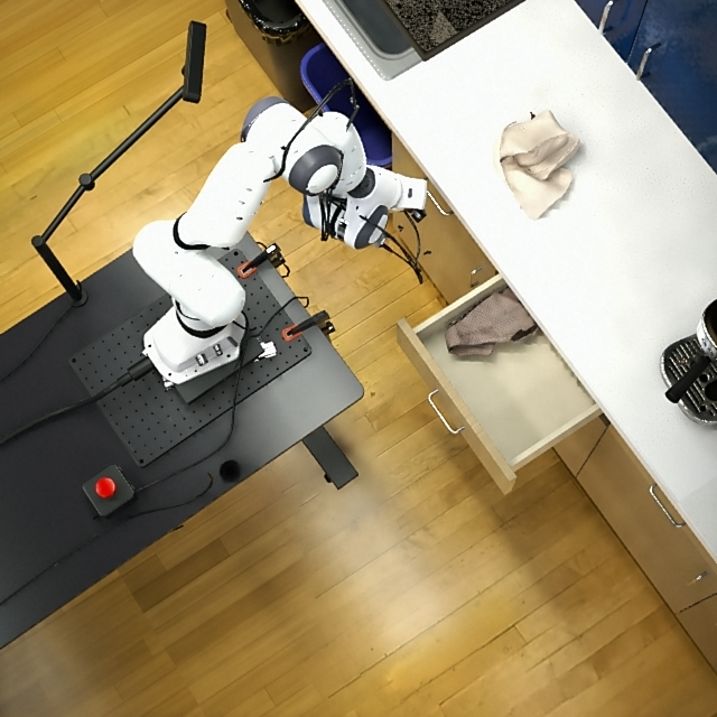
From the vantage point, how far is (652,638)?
3510mm

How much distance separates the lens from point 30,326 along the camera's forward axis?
9.848 feet

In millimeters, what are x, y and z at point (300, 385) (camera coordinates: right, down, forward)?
(-127, 60, 2941)

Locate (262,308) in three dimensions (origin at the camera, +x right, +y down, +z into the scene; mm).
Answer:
(-214, -111, 2983)

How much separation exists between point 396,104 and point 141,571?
144.5 centimetres

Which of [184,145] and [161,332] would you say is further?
[184,145]

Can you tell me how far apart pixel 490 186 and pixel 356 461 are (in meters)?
1.01

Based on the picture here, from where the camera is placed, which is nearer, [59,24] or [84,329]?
[84,329]

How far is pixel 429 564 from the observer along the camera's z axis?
3.58m

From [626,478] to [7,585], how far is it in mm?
1409

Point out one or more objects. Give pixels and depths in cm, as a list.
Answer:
- portafilter [677,392]: 262.0 cm
- cabinet door [642,540]: 330.2 cm
- beige cloth [550,140]: 293.9 cm

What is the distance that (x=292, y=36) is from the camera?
11.672ft

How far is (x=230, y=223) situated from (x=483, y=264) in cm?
84.5

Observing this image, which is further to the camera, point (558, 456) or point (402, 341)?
point (558, 456)

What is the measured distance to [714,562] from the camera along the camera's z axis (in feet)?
9.41

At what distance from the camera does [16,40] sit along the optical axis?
4.07 meters

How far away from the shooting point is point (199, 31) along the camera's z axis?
2.68 m

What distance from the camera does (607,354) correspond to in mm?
2849
